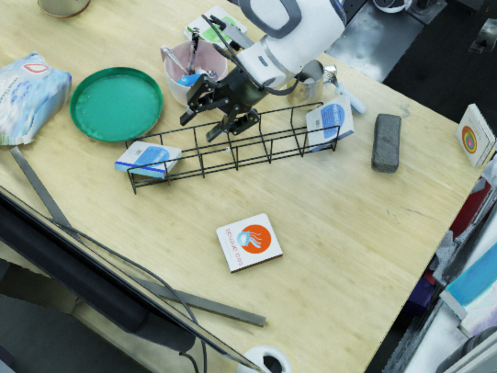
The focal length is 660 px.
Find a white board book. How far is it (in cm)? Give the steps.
Position in the image: (480, 139)
Edges: (463, 115), (487, 156)
Apparent size = sqrt((487 - 463)**2 + (156 - 115)**2) = 48 px
Physical size ~ 9.6 cm
Depth = focal length * physical size / apparent size = 660 * 9.6 / 48 = 132.0 cm
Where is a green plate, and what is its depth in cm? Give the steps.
Position in the image: (111, 107)
Edges: (69, 105), (162, 105)
Apparent size = 162 - 69 = 93 px
Physical size ~ 18.6 cm
Depth = focal length * physical size / apparent size = 660 * 18.6 / 93 = 132.0 cm
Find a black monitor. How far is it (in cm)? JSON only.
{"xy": [21, 227], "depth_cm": 78.4}
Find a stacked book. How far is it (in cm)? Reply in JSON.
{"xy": [466, 287], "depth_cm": 118.2}
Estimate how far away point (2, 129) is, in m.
1.251
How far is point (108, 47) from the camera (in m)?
1.434
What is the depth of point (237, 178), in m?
1.289
